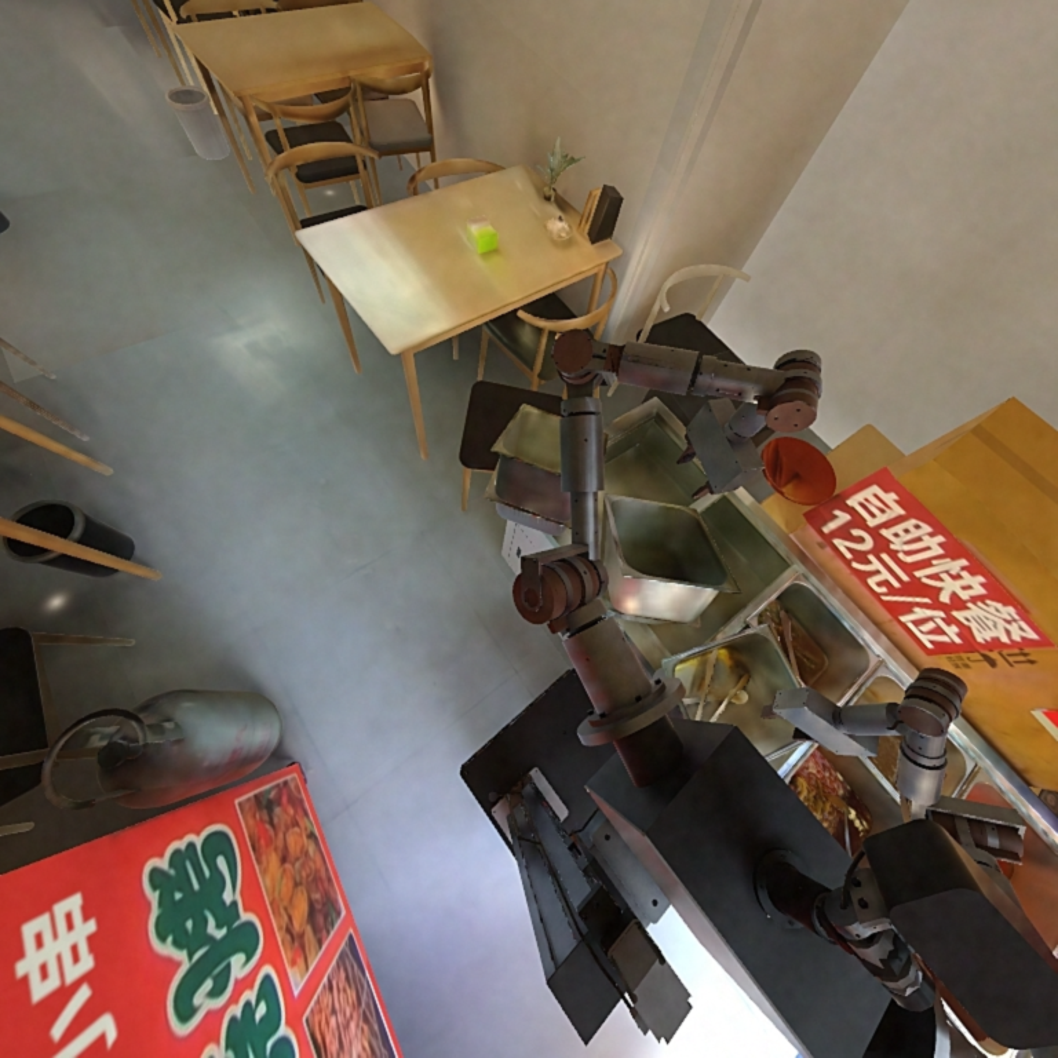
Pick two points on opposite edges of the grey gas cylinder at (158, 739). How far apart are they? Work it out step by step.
Physical span ≈ 29.9 cm
Edge pixels: (146, 698), (176, 801)
Apparent span = sqrt((176 - 146)^2 + (801 - 698)^2) = 107 px
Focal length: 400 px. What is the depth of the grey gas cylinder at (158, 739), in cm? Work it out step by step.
Depth = focal length * physical span / apparent span = 400 * 29.9 / 107 = 111.8 cm
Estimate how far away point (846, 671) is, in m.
1.20
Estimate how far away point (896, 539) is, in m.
1.07
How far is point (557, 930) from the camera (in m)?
0.60
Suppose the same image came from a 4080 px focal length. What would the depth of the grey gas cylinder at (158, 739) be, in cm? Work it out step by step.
Depth = focal length * physical span / apparent span = 4080 * 29.9 / 107 = 1140.1 cm
